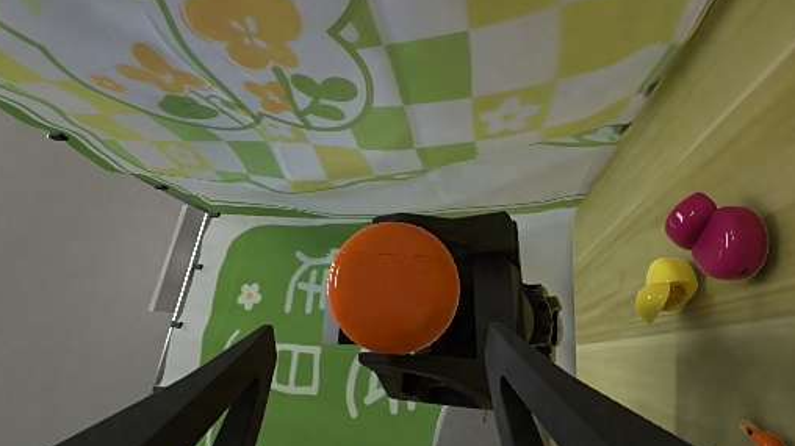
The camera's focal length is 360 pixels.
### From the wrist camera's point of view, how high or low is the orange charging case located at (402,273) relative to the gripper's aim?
Up 0.9 cm.

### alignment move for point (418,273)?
Right 1.3 cm, up 0.9 cm.

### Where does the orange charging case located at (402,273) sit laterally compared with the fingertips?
Right 0.7 cm.

